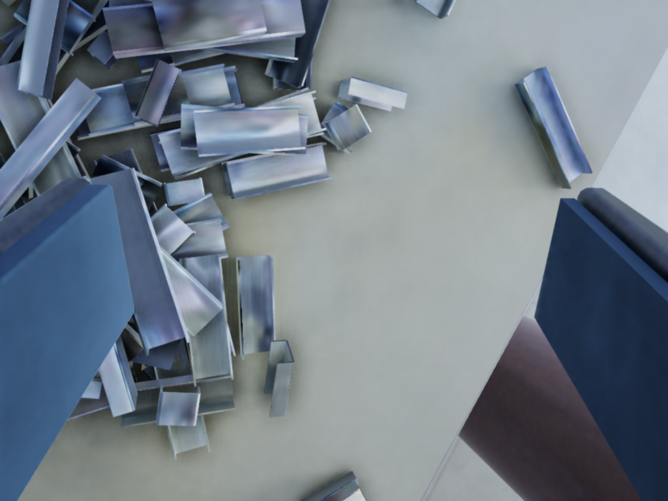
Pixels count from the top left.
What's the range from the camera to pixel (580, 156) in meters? 0.226
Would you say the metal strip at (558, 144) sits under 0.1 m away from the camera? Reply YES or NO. NO
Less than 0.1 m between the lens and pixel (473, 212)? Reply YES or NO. NO
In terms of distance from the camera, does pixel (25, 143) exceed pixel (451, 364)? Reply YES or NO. NO
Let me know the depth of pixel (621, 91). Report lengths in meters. 0.232
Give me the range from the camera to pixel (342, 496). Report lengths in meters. 0.212
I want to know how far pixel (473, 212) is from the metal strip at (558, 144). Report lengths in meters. 0.048
